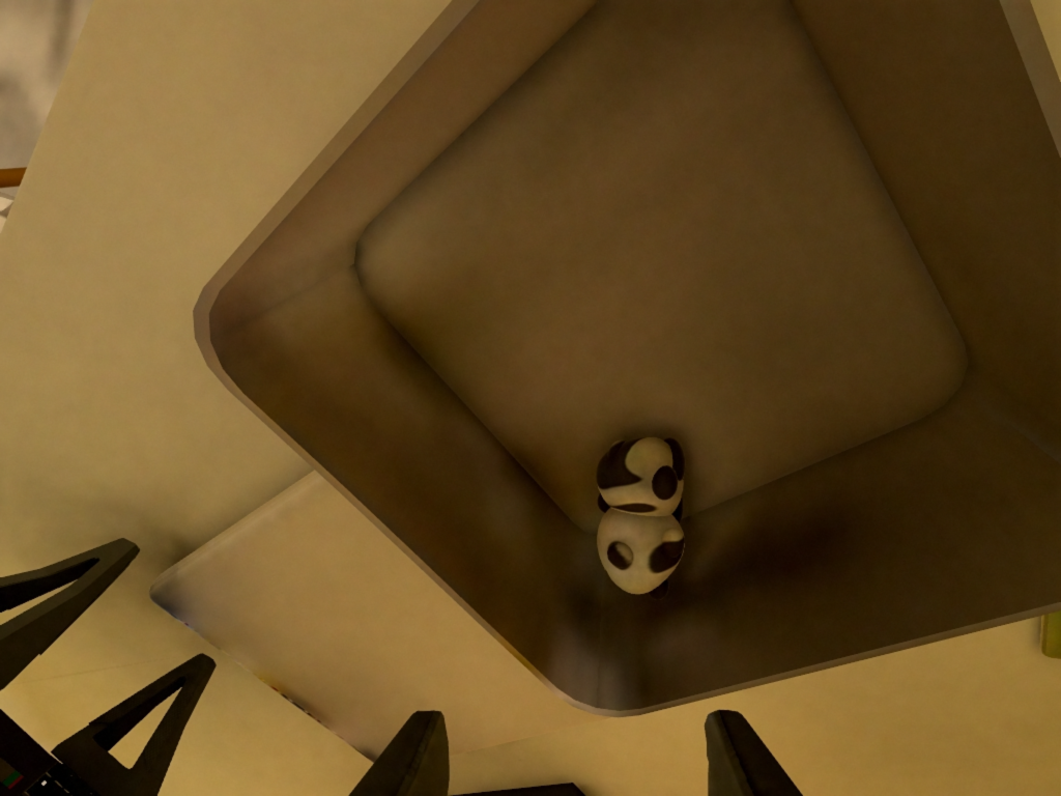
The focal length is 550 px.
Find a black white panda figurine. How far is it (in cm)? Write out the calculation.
Location: (633, 542)
Endpoints: (639, 593), (641, 437)
Size in the image = √((641 - 639)² + (593 - 437)²) = 156 px
Actual size ≈ 5.4 cm
Distance from the camera = focal length × actual size / size in the image = 550 × 5.4 / 156 = 19.0 cm
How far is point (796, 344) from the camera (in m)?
0.18
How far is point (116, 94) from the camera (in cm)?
18.2
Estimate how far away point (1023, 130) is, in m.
0.09
